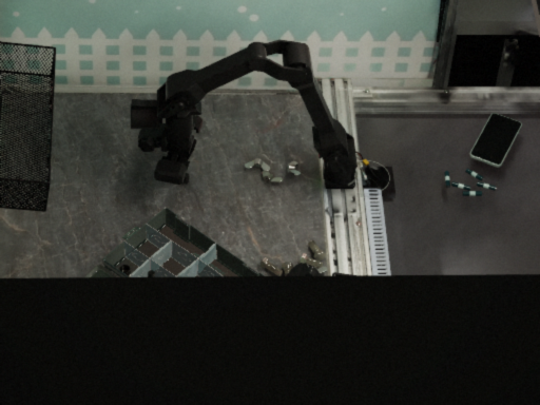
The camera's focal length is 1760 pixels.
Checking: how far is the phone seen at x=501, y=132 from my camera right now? 397 centimeters
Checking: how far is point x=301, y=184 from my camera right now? 384 centimeters
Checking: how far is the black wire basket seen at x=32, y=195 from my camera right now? 329 centimeters
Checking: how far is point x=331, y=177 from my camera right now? 382 centimeters
